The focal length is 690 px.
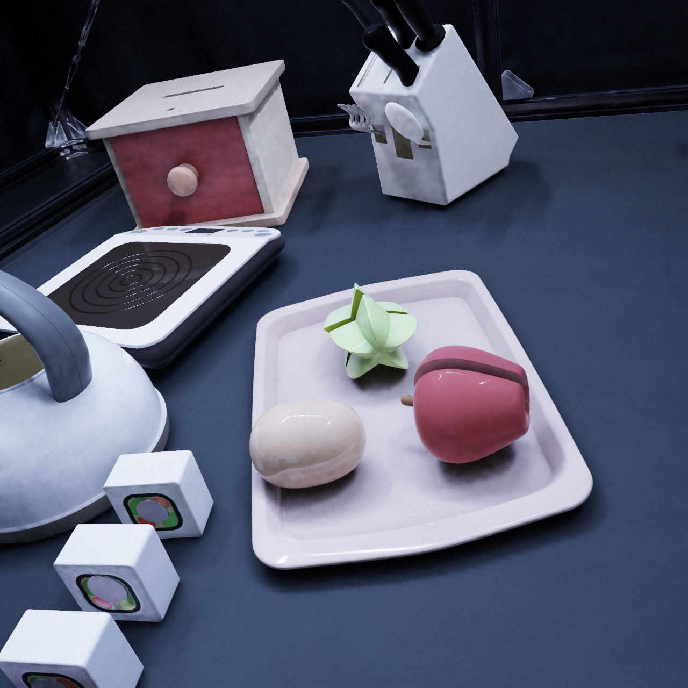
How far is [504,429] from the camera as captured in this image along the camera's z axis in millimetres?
299

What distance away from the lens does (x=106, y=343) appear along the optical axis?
1.225 feet

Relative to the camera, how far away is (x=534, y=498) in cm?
28.7

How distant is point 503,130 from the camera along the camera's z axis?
589 mm

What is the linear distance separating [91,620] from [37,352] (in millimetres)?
125

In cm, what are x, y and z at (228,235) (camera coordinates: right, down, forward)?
(-8.9, -8.3, 53.1)

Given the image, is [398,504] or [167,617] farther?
[398,504]

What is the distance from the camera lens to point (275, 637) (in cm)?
27.1

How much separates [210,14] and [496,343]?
607 millimetres

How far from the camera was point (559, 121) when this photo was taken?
69.2 centimetres

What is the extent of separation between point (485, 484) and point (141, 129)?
42.4 cm

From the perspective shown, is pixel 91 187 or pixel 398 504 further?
pixel 91 187

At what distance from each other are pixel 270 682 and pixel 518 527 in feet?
0.386

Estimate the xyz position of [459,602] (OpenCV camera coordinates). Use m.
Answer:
(0.045, 0.100, 0.268)

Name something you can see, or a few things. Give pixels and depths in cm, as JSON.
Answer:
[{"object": "toy knife", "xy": [388, 49], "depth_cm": 48.2}, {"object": "beige egg", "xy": [338, 443], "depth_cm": 30.9}, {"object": "wooden box", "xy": [223, 119], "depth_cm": 56.9}, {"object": "red toy apple", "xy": [488, 404], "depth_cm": 29.7}, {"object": "toy spoon", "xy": [405, 128], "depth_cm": 51.8}, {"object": "white sushi block", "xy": [185, 510], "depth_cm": 31.2}]

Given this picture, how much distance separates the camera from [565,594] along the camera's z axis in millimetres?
262

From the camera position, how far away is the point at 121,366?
36.4cm

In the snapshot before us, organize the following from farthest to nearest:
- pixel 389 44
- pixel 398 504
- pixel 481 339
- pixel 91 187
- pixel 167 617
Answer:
pixel 91 187, pixel 389 44, pixel 481 339, pixel 398 504, pixel 167 617
